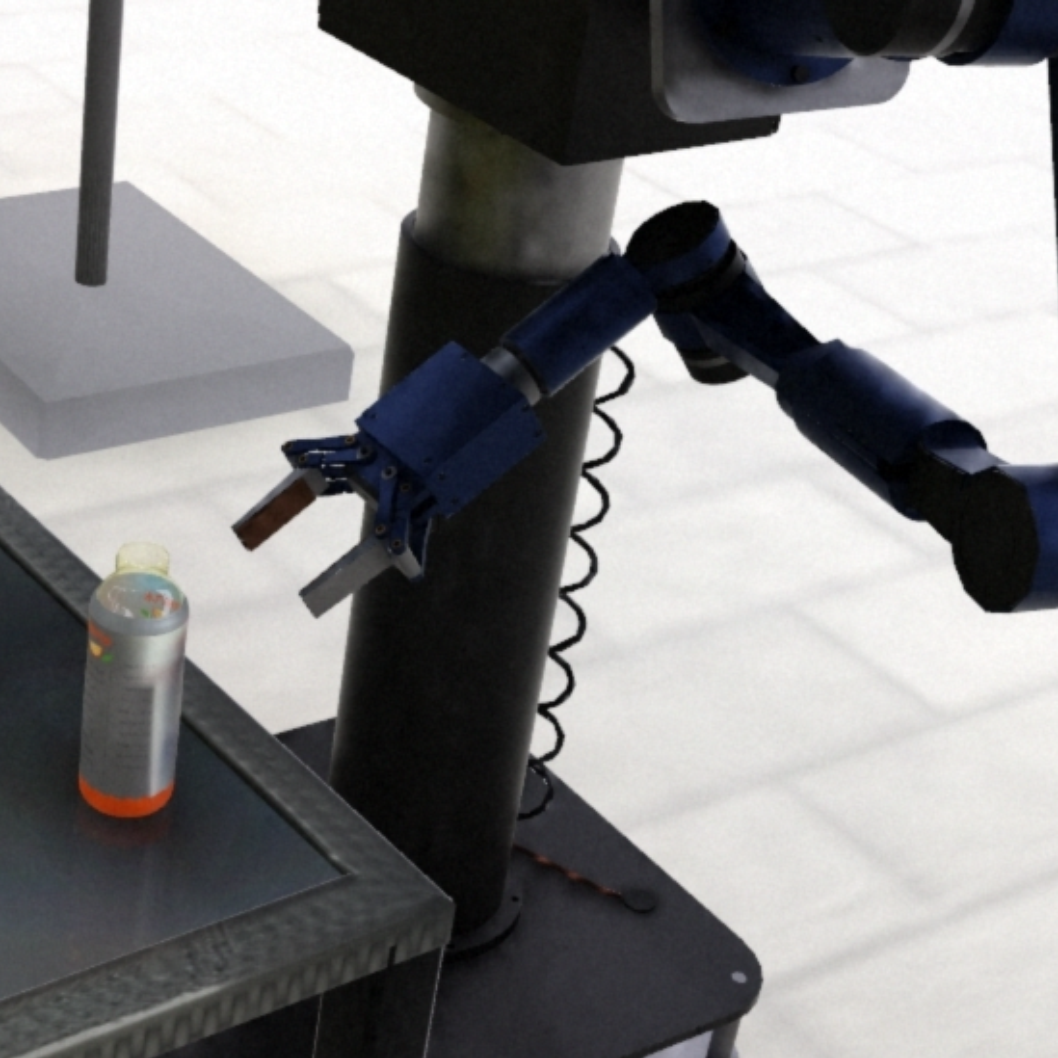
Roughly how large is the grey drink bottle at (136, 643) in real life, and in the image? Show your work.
Actual size ≈ 17.3 cm
Endpoints: (125, 816), (143, 541)
Size in pixels = √((143 − 125)² + (816 − 541)²) = 276 px
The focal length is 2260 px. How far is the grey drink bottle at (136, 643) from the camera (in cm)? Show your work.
Distance = focal length × actual size ÷ size in pixels = 2260 × 17.3 ÷ 276 = 141.7 cm
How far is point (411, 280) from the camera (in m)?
1.596
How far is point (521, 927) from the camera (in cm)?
188.7
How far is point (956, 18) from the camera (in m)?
1.084
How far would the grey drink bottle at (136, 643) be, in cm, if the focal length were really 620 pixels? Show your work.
Distance = focal length × actual size ÷ size in pixels = 620 × 17.3 ÷ 276 = 38.9 cm
